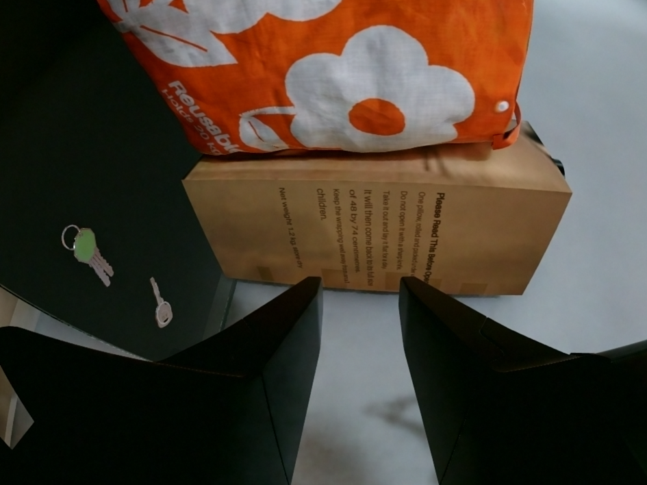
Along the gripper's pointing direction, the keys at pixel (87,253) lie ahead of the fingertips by 4 inches.
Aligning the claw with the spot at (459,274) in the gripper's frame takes 5 inches right and 5 inches down.
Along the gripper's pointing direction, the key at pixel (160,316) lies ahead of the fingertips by 7 inches.
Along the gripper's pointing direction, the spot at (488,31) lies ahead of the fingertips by 6 inches.
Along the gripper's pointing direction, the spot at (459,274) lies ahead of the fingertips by 11 inches.
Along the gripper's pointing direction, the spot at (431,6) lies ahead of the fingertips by 5 inches.
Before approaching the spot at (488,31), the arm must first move 4 inches right and 5 inches up.
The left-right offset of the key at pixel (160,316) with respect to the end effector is 8 inches left.
